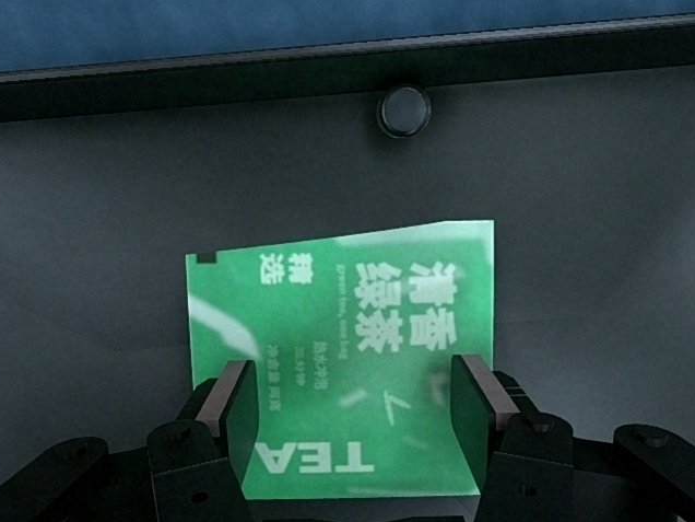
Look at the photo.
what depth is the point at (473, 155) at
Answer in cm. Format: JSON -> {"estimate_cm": 15}
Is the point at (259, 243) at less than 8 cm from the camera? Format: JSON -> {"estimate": false}
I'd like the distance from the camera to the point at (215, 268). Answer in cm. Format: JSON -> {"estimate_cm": 16}
